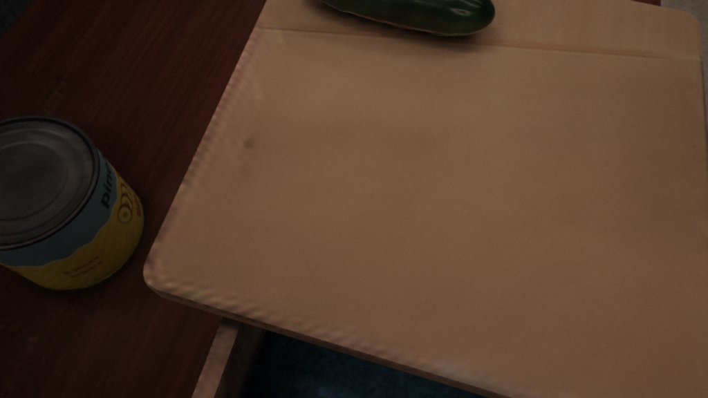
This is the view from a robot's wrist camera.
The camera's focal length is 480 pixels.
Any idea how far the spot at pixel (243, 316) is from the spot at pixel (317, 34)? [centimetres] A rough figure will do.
10
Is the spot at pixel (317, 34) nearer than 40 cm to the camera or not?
yes
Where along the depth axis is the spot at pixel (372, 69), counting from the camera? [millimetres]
164
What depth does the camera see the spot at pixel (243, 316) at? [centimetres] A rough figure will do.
13
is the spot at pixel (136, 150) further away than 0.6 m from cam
no
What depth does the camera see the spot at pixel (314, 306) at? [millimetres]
130
